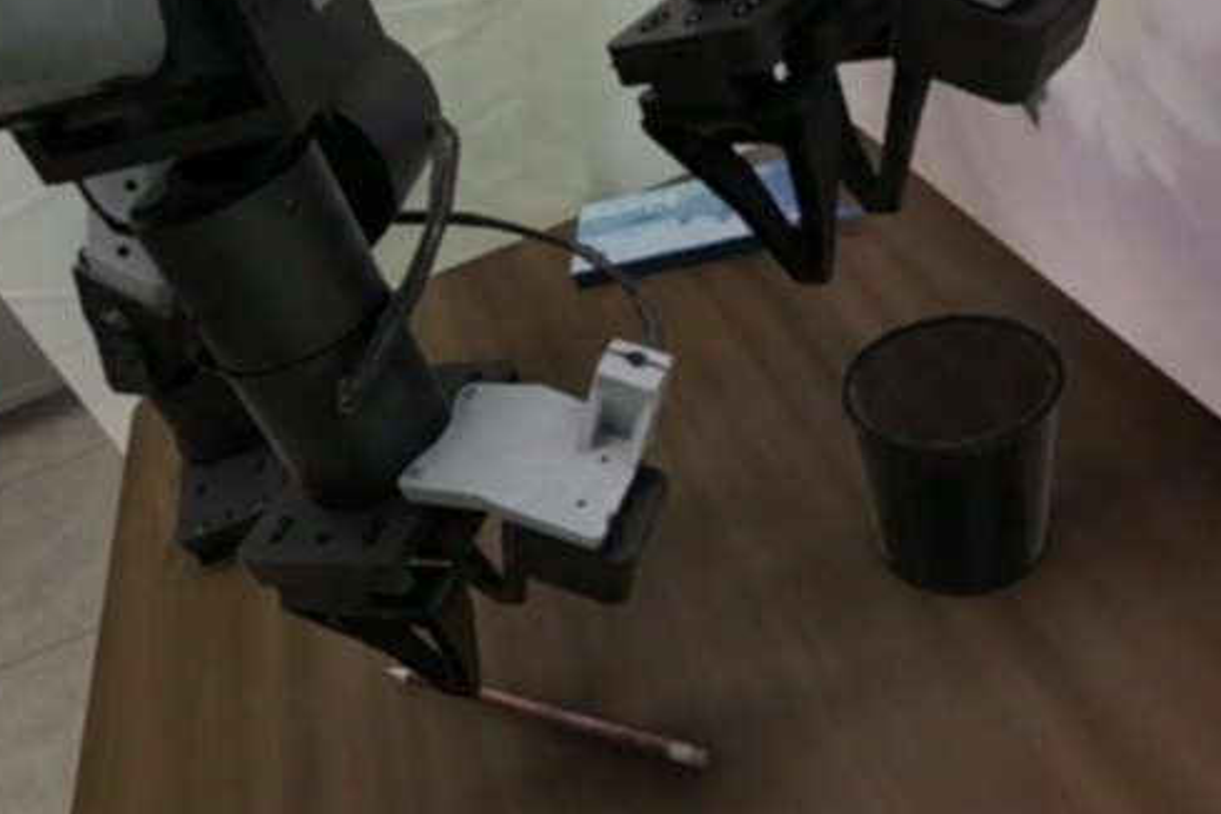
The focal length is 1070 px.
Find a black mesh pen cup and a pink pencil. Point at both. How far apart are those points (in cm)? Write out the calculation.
Black mesh pen cup: pixel (970, 518), depth ≈ 44.5 cm
Pink pencil: pixel (605, 730), depth ≈ 47.7 cm
Offset across the image ≈ 17.9 cm
Depth offset = 47.7 − 44.5 = 3.2 cm
Distance = √(offset across the image² + depth offset²) = √(17.9² + 3.2²) = 18.2 cm
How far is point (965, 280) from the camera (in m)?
0.646
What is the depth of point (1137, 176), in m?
0.466
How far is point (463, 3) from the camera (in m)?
0.700
